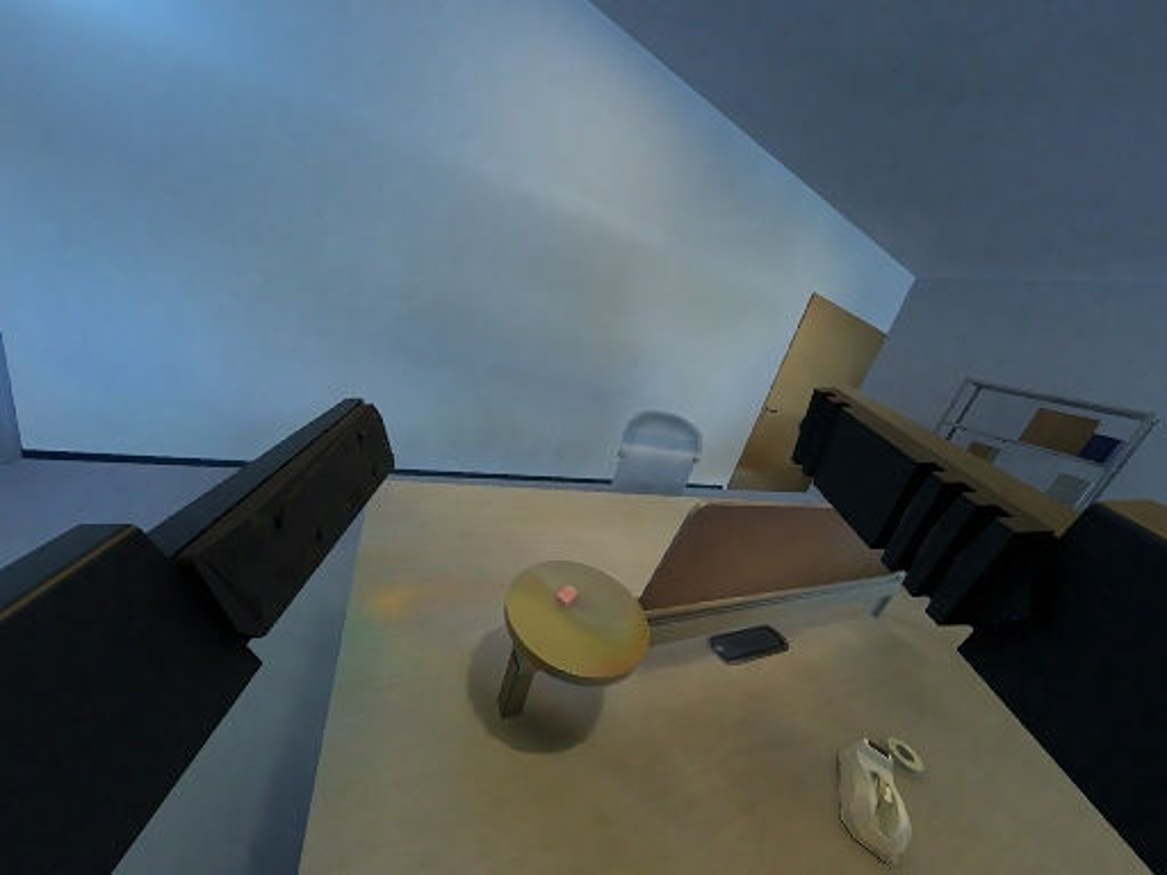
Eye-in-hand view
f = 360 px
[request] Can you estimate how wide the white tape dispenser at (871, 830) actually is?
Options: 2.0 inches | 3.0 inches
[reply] 3.0 inches
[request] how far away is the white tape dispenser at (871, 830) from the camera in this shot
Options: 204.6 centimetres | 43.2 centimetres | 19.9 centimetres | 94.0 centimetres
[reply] 43.2 centimetres
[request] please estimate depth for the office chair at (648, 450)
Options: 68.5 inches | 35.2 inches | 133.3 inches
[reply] 68.5 inches
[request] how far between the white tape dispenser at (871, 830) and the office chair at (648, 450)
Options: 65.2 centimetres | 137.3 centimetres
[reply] 137.3 centimetres
